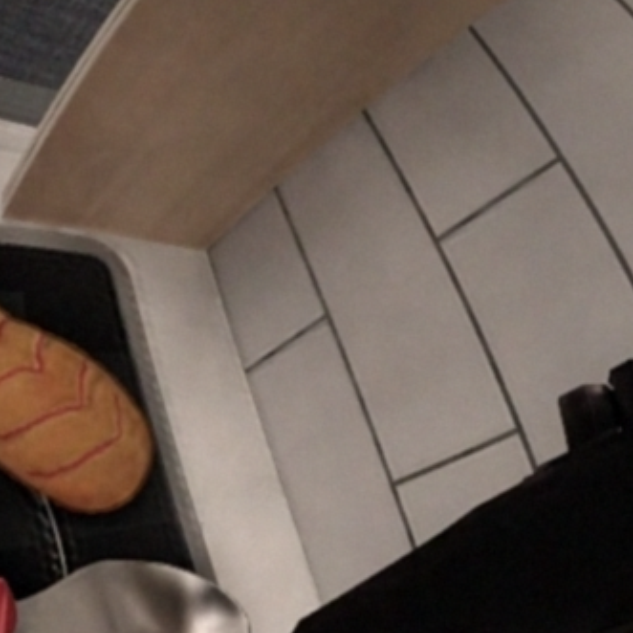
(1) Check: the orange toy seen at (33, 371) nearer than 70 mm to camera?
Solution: Nope.
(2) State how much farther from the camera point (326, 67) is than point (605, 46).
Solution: Estimated 23 mm.
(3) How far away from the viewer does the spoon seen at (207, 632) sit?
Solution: It's roughly 105 mm from the lens.
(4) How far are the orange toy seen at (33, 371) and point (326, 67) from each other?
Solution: They're about 100 mm apart.
